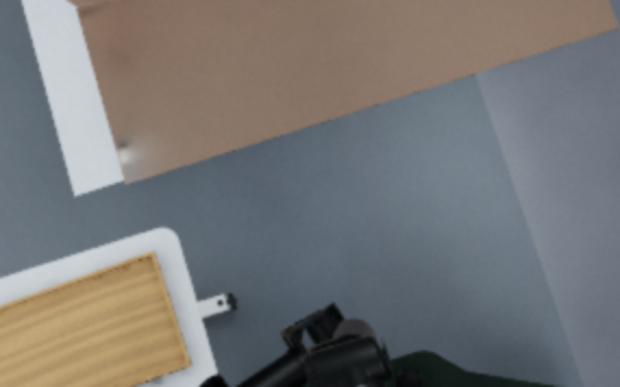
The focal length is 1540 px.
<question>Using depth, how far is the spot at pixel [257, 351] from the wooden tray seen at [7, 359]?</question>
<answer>about 0.92 m</answer>
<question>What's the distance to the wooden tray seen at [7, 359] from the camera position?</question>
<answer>about 3.31 m</answer>
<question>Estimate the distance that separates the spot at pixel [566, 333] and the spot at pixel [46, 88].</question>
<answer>about 1.56 m</answer>
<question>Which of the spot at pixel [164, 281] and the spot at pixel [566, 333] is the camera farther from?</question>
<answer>the spot at pixel [566, 333]</answer>
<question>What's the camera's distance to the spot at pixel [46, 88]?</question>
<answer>about 4.24 m</answer>
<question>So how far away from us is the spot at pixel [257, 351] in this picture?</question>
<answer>about 4.06 m</answer>
